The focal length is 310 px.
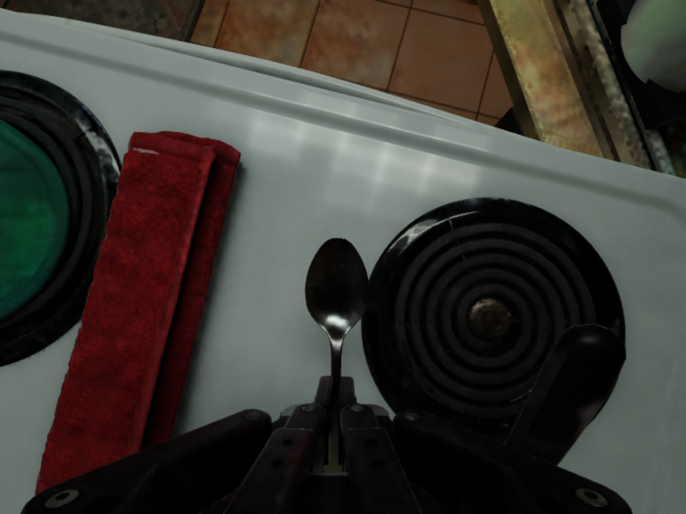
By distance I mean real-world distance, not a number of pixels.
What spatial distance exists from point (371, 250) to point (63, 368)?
25.3 centimetres

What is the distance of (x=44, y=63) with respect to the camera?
257 mm

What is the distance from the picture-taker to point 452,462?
0.094 meters

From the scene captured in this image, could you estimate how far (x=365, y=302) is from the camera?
154 mm

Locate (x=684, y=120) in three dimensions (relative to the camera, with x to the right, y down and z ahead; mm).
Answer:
(411, -165, 370)

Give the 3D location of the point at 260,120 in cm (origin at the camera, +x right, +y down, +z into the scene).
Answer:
(-6.6, -10.9, 24.8)

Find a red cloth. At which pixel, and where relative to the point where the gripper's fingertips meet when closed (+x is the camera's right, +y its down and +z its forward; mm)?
(119, 399), offset (-145, 25, 54)

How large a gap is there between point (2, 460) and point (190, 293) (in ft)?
0.652

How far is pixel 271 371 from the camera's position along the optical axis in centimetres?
23.2

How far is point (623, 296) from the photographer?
228 mm

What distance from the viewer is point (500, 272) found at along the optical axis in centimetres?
22.0

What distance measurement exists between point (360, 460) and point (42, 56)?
0.383 metres

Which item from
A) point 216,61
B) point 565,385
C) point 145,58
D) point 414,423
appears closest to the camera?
point 414,423

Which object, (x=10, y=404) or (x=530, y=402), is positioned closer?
(x=530, y=402)

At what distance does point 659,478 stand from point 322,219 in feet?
0.987

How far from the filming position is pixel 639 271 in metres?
0.229

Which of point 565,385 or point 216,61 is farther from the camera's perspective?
point 216,61

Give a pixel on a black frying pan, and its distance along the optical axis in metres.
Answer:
(554, 424), 0.145 metres

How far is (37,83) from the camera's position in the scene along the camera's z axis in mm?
252
